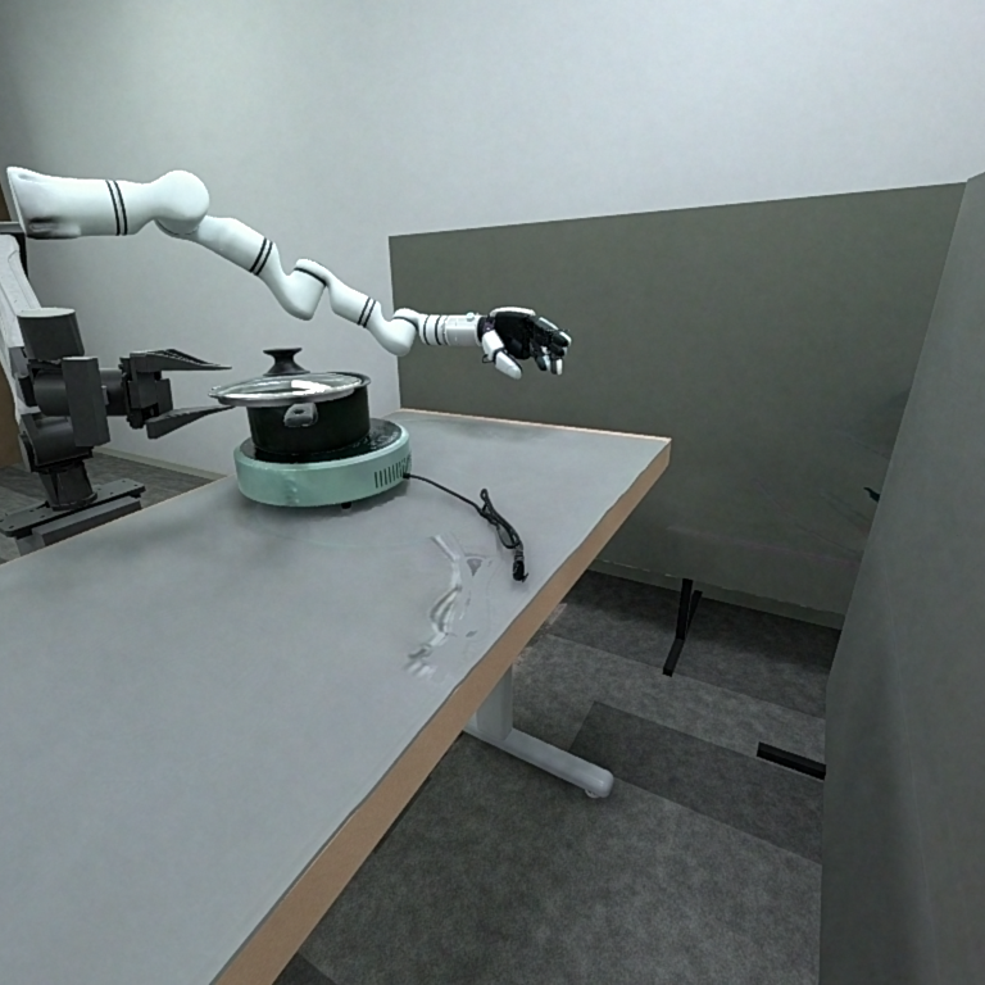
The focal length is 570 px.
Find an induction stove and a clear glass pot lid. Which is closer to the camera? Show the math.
Induction stove: pixel (318, 481), depth ≈ 75.5 cm
Clear glass pot lid: pixel (280, 384), depth ≈ 67.7 cm
Depths: 67.7 < 75.5
Closer to the camera: clear glass pot lid
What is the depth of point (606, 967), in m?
0.94
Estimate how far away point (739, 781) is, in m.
1.24
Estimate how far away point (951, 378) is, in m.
0.82
